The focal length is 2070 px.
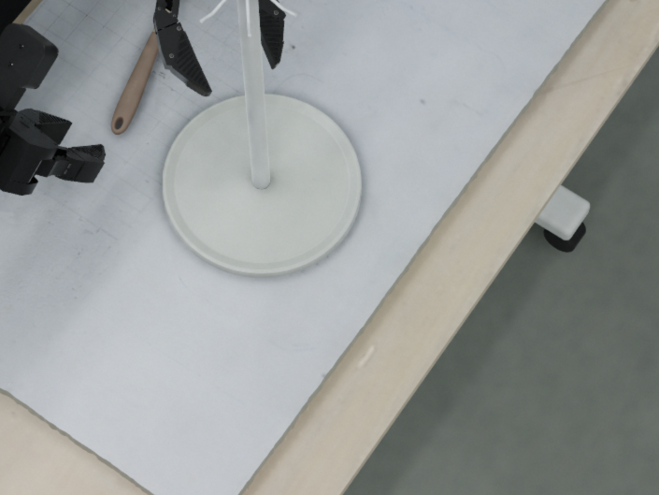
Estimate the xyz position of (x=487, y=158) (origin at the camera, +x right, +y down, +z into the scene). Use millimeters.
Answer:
(169, -95, 2214)

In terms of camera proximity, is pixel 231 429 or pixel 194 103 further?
pixel 194 103

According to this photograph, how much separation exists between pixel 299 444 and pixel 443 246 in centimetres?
26.5

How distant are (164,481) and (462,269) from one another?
386mm

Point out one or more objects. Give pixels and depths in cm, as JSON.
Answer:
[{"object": "beige spatula", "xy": [136, 81], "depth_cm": 221.0}, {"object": "white utensil stand", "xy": [239, 181], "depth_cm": 217.0}]

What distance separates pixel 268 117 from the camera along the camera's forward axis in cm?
220.3

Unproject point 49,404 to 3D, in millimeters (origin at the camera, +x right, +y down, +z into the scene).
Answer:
(-282, 158, 2082)

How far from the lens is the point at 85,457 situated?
2080 millimetres

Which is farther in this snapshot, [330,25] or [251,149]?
[330,25]

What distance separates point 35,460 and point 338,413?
0.308 m

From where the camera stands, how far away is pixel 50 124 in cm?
209.3

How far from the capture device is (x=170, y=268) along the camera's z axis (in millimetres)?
2142

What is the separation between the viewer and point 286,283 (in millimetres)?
2137

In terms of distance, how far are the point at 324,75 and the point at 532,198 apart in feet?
0.854

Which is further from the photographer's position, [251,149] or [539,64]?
[539,64]

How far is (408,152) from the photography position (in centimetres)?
220.1

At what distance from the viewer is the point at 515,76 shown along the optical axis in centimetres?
224.1

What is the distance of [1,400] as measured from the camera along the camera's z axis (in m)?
2.103
